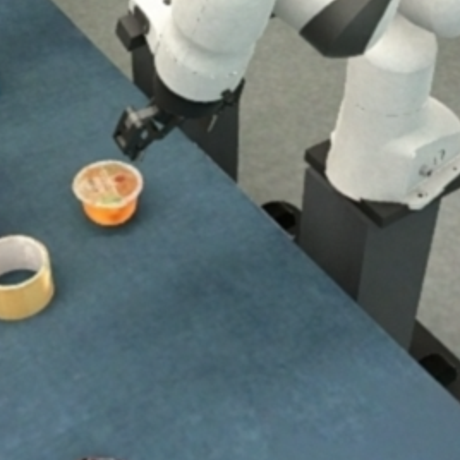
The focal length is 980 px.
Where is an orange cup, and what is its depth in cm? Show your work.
Pixel: (115, 201)
Opposite edges: (73, 193), (138, 193)
Apparent size = 138 - 73 = 65 px
Physical size ~ 8.3 cm
Depth = focal length * physical size / apparent size = 980 * 8.3 / 65 = 125.1 cm
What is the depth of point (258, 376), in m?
1.132
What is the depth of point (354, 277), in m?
1.410
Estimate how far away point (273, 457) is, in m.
1.054
